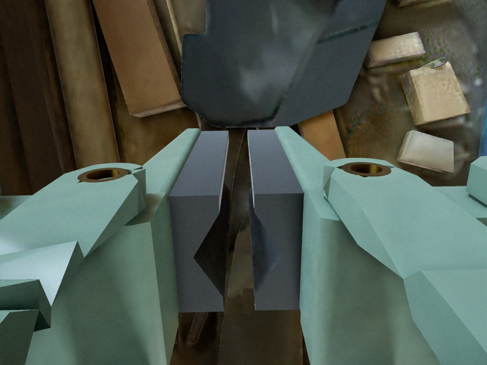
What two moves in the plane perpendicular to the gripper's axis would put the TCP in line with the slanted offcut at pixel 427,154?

right 100 mm, then down 19 mm

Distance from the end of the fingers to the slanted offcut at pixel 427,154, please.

about 134 mm

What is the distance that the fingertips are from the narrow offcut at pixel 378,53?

about 132 mm

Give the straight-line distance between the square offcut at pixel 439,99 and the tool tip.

about 139 mm

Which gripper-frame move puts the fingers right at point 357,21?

right 61 mm, then up 47 mm, then forward 103 mm

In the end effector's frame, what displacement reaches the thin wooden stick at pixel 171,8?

left 38 mm, then up 55 mm, then forward 125 mm

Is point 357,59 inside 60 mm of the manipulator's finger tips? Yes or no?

no

